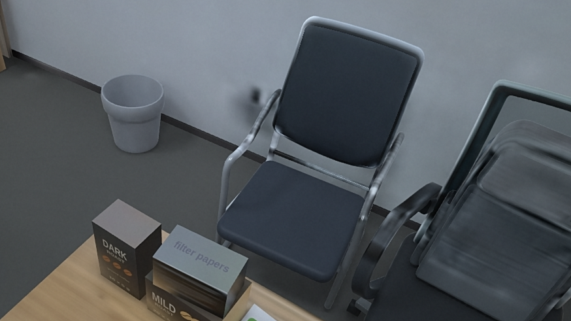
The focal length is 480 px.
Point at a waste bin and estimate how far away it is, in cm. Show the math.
Pixel: (132, 113)
Edges: (128, 152), (134, 73)
Apparent size = √((134 - 128)² + (152 - 73)²) = 79 px
True size ≈ 36.3 cm
Distance = focal length × true size / apparent size = 480 × 36.3 / 79 = 220.6 cm
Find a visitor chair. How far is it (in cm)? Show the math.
Pixel: (325, 80)
Edges: (268, 259), (365, 28)
Apparent size = √((365 - 268)² + (259 - 28)²) = 251 px
True size ≈ 78.0 cm
Distance = focal length × true size / apparent size = 480 × 78.0 / 251 = 149.2 cm
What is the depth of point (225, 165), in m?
1.543
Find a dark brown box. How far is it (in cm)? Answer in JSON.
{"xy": [126, 235], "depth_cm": 79.1}
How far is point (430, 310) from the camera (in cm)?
133.0
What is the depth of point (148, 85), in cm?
224.7
